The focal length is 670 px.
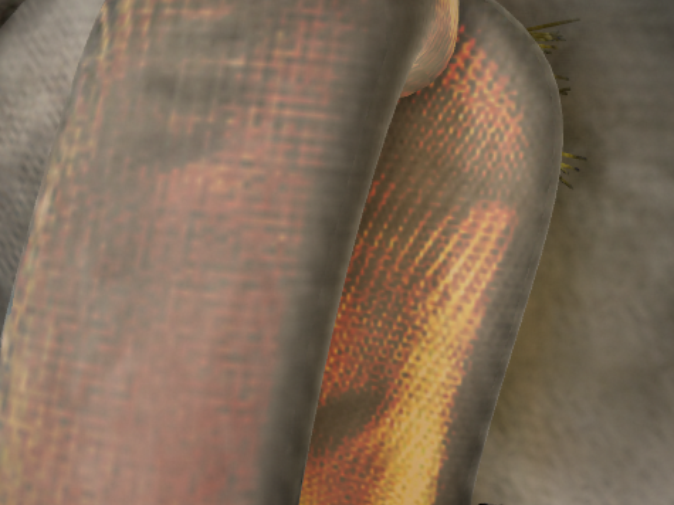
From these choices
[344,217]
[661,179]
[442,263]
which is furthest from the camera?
[661,179]

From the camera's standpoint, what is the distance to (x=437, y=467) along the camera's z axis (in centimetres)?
7.9

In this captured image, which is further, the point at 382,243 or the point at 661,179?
the point at 661,179

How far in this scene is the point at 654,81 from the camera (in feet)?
0.36

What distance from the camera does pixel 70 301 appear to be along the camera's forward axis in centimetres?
5.0

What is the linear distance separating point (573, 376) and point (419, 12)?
83mm

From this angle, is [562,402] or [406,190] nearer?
[406,190]

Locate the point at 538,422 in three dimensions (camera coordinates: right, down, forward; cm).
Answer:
(3.7, 3.1, 12.2)

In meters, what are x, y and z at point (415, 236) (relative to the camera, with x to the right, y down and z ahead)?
(0.009, -0.002, 0.078)

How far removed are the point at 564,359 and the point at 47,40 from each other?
0.13 meters

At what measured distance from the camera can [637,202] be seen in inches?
4.45

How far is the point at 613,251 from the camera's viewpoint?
11.5cm

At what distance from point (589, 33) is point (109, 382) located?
0.324 ft

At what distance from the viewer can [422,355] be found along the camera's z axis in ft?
0.26

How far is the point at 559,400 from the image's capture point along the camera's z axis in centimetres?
12.1

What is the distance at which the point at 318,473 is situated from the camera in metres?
0.08

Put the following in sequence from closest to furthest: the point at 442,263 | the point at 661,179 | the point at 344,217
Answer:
the point at 344,217 < the point at 442,263 < the point at 661,179

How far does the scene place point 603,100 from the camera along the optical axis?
0.11 meters

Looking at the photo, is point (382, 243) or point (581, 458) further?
point (581, 458)

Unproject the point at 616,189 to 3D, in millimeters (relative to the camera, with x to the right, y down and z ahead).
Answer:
(47, -11, 114)

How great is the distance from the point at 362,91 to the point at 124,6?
2.2 cm

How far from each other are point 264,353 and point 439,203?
0.04 m

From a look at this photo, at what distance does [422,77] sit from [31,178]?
0.11 m
